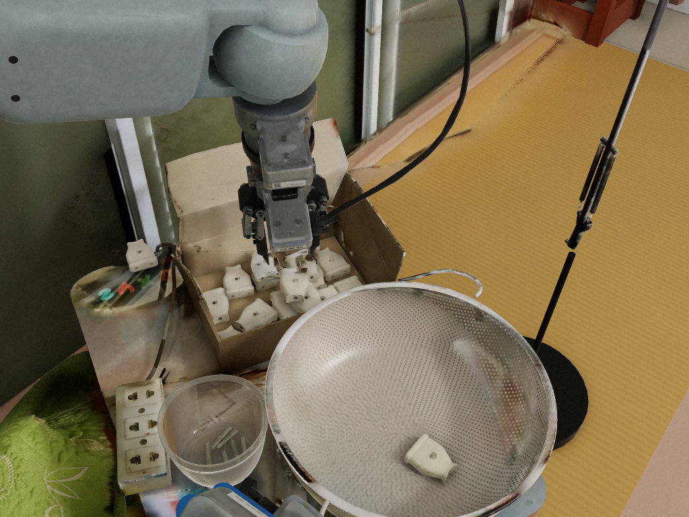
1. Verify: the white power strip at (134,470) has smaller depth from the camera than point (676,230). Answer yes or no.
Yes
2. In terms of distance from the camera, does point (576,185) exceed the steel colander at (361,427)? Answer yes or no.
Yes
3. What is the depth value of the clear bowl at (206,410)? In centimeters, please. A rough figure will do.
Its depth is about 76 cm.
4. Depth to the white plastic housing at (136,259), please. In centimeters, please. A rough figure will do.
Close to 93 cm.
5. Distance of point (414,125) from the lens? In centimeters, please. A rough figure will do.
It's roughly 174 cm from the lens.
6. Is it point (273,15) or point (228,369) that's farther from the camera?
point (228,369)
7. Is distance camera to point (572,136) smaller than 400 cm? Answer yes or no.
Yes
